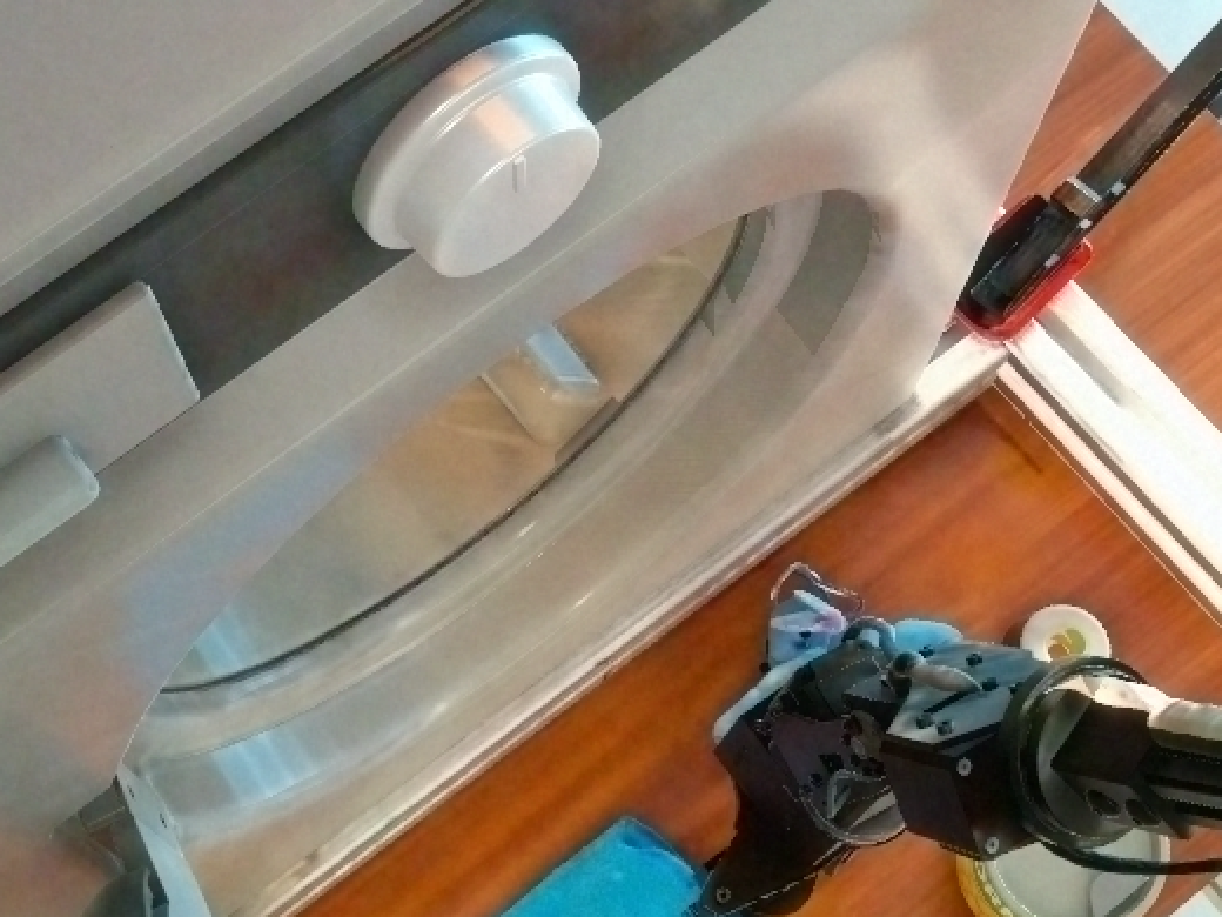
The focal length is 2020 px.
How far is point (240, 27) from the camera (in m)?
0.323
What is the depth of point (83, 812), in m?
0.517
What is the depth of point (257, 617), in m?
0.669
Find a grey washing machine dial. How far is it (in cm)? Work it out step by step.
Location: (515, 156)
Edges: (395, 248), (577, 65)
Apparent span = √((577 - 395)² + (248 - 65)²) = 258 px
True span ≈ 4.8 cm
Distance = focal length × true span / apparent span = 2020 × 4.8 / 258 = 37.6 cm
